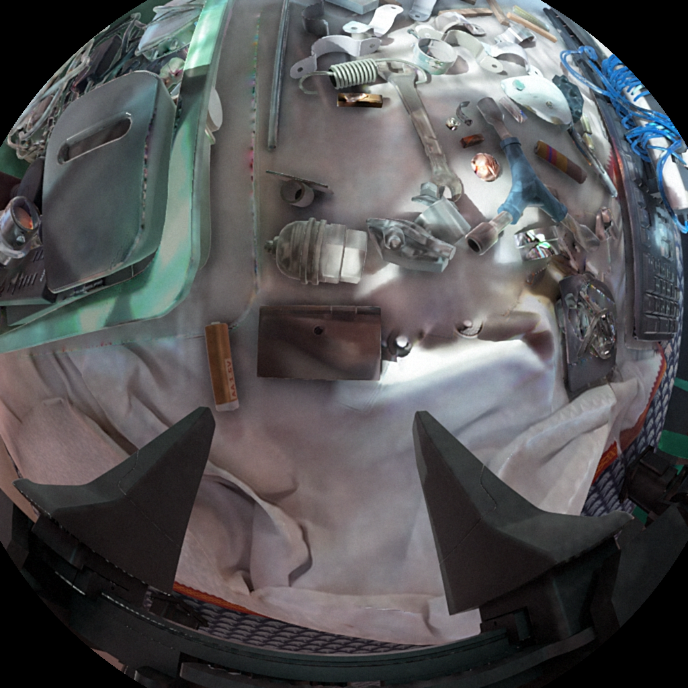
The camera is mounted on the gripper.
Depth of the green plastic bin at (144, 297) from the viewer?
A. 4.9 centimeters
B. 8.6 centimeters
B. 8.6 centimeters

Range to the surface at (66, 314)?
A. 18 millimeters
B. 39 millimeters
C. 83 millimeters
C. 83 millimeters

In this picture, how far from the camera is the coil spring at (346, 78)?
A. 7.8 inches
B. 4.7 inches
B. 4.7 inches

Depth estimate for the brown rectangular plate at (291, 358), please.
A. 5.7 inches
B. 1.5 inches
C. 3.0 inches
A. 5.7 inches

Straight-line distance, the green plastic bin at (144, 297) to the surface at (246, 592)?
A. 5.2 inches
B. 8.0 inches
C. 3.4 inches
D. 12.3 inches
B. 8.0 inches

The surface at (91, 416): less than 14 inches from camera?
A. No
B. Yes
B. Yes

